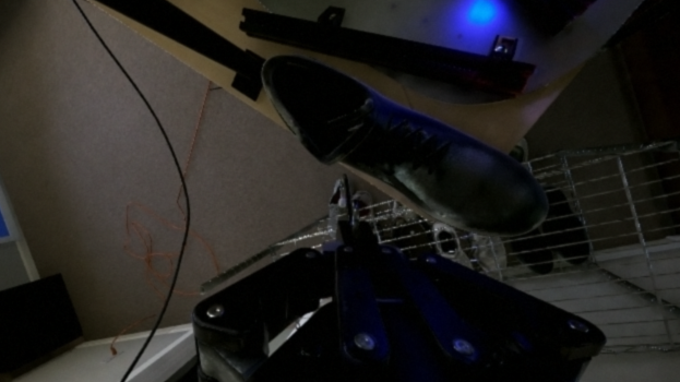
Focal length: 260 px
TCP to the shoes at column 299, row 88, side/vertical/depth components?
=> left: 3.8 cm, then up: 10.5 cm, then forward: 19.2 cm
